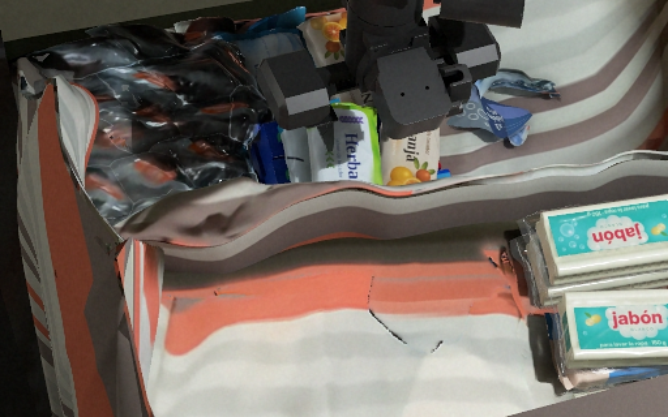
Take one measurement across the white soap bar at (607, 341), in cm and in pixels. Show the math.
Real span ≈ 6.4 cm
Opposite edges: (605, 289), (609, 371)
Span in pixels = √((609 - 605)² + (371 - 289)²) = 82 px
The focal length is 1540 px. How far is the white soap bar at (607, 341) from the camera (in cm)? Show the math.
Depth = focal length × real span / span in pixels = 1540 × 6.4 / 82 = 120.2 cm
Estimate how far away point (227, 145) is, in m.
1.346
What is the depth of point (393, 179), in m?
1.316
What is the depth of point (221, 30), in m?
1.429
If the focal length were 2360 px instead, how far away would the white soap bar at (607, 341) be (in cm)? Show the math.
Depth = focal length × real span / span in pixels = 2360 × 6.4 / 82 = 184.2 cm
